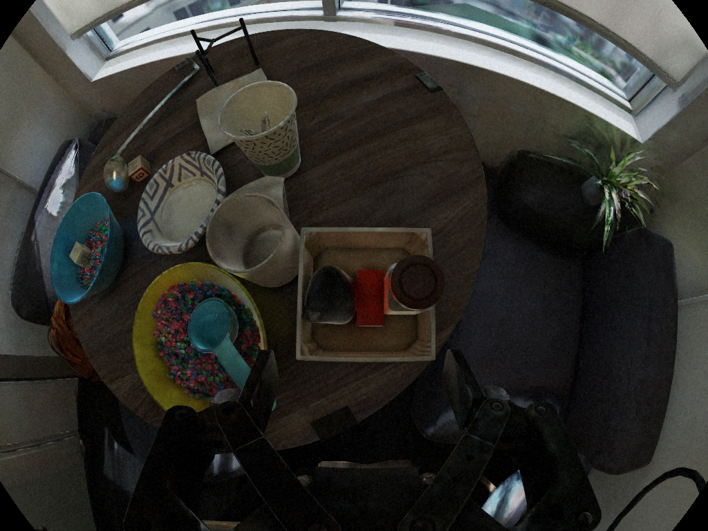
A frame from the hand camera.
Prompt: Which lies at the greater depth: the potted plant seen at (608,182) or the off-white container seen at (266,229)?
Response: the potted plant

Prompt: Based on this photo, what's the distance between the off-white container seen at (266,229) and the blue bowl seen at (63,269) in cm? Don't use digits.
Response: thirty-eight centimetres

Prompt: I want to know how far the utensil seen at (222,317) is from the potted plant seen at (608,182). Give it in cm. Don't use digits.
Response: one hundred twenty-one centimetres

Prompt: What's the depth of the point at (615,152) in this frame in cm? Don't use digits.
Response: seventy-three centimetres

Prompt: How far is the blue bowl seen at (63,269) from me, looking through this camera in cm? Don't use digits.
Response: thirty centimetres

